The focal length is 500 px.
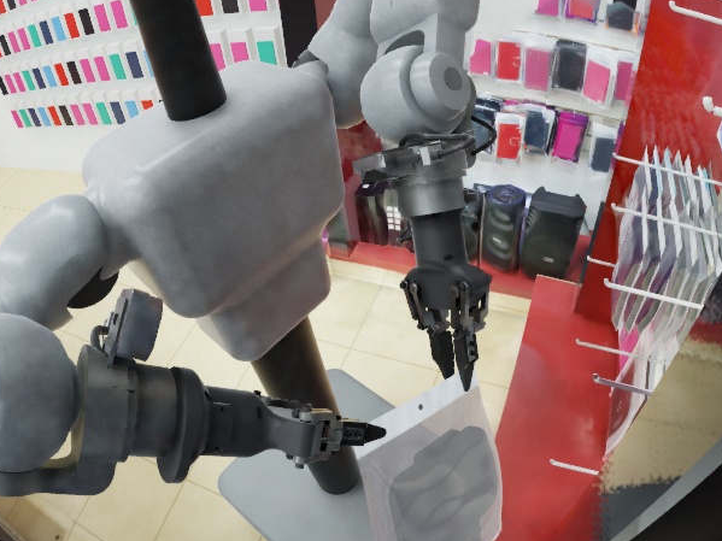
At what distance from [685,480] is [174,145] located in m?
0.543

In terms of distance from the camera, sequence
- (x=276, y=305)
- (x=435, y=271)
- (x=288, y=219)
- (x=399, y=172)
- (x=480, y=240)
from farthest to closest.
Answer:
(x=480, y=240) > (x=276, y=305) > (x=288, y=219) > (x=435, y=271) > (x=399, y=172)

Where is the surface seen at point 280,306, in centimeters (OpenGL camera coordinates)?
(-11.9, -5.2, -72.3)

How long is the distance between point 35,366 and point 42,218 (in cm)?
28.3

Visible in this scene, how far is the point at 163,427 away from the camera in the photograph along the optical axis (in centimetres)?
28.3

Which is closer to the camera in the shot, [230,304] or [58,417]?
[58,417]

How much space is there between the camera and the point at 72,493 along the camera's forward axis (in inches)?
9.93

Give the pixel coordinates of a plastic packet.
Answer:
(441,536)

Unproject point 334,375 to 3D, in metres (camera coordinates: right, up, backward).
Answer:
(-0.089, -0.339, -1.590)

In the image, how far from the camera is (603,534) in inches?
15.50

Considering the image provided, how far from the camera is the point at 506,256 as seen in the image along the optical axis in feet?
6.456

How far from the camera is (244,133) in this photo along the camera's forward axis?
1.722ft

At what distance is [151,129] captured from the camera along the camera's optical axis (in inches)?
20.79

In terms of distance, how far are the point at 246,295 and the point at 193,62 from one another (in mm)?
310

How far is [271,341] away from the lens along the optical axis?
2.434 feet

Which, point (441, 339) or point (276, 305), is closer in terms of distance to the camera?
point (441, 339)

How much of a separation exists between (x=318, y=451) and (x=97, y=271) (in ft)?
1.031

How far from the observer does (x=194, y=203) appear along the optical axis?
0.508 metres
